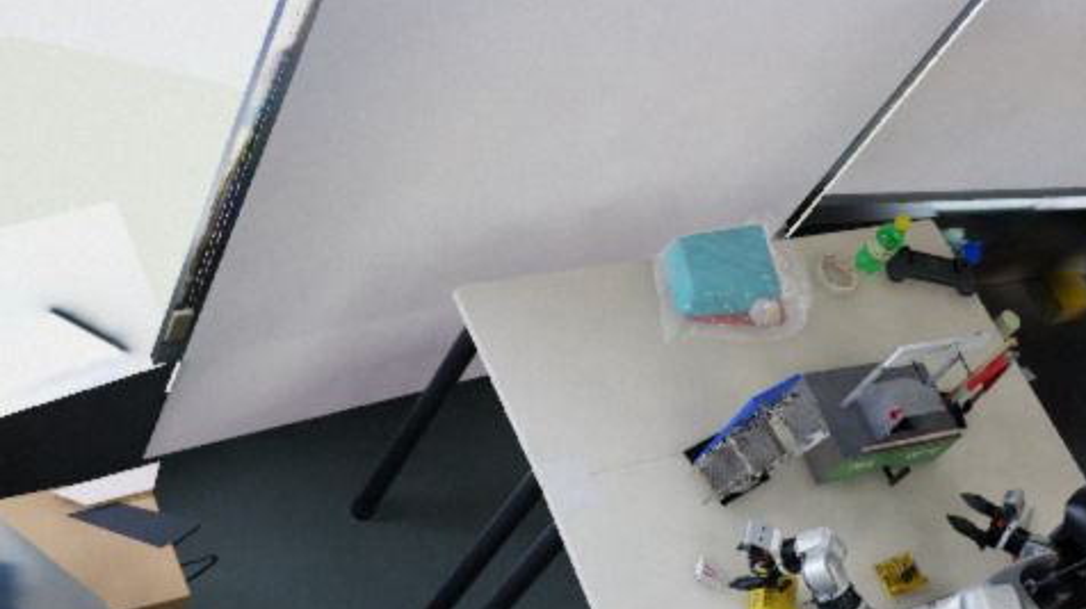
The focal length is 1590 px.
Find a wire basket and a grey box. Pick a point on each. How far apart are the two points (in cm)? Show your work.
Wire basket: at (735, 464), depth ≈ 276.4 cm
Grey box: at (888, 400), depth ≈ 286.9 cm
Difference across the image ≈ 29.9 cm
Depth difference = 286.9 − 276.4 = 10.5 cm
Total distance = √(difference across the image² + depth difference²) = √(29.9² + 10.5²) = 31.7 cm
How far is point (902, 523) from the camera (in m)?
2.97
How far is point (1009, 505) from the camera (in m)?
2.84
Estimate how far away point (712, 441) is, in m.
2.74
